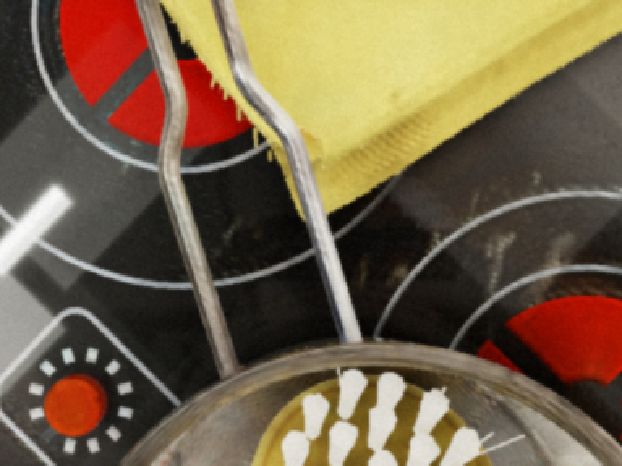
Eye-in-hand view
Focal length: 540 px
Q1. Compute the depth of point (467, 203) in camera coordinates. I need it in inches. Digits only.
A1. 4.3

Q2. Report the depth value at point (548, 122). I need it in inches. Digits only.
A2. 4.3

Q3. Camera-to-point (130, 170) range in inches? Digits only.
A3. 4.2

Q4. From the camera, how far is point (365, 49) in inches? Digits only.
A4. 3.9

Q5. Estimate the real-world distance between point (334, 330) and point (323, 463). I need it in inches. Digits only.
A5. 1.0

